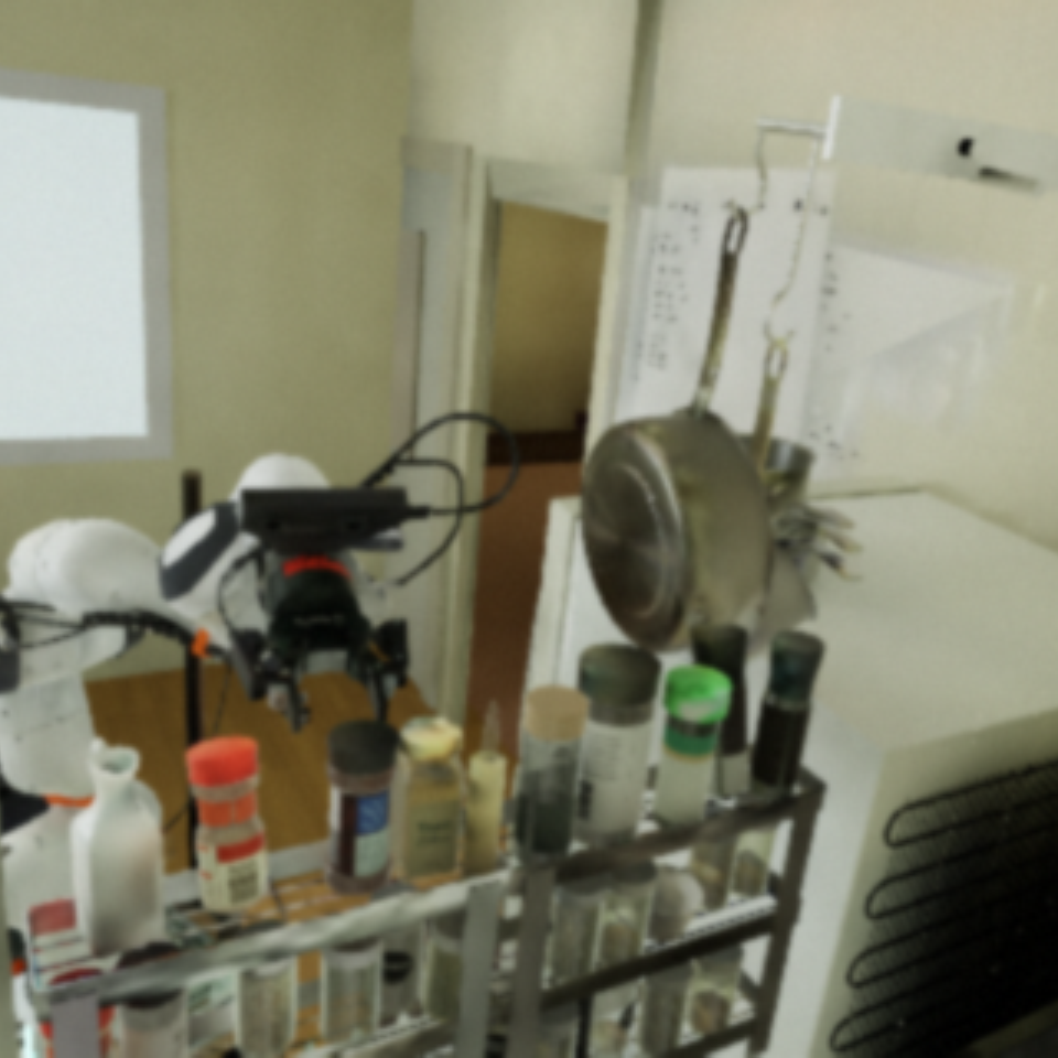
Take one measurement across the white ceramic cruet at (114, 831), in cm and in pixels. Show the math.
Real size ≈ 13.3 cm
Edge pixels: (109, 747), (123, 951)
Size in the image = √((123 − 109)² + (951 − 747)²) = 204 px
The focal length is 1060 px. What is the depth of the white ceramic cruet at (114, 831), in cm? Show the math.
Depth = focal length × real size / size in the image = 1060 × 13.3 / 204 = 69.1 cm
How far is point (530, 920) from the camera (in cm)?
80.6
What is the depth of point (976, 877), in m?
1.251
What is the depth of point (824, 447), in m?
2.253
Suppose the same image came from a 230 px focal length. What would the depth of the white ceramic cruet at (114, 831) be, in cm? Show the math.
Depth = focal length × real size / size in the image = 230 × 13.3 / 204 = 15.0 cm
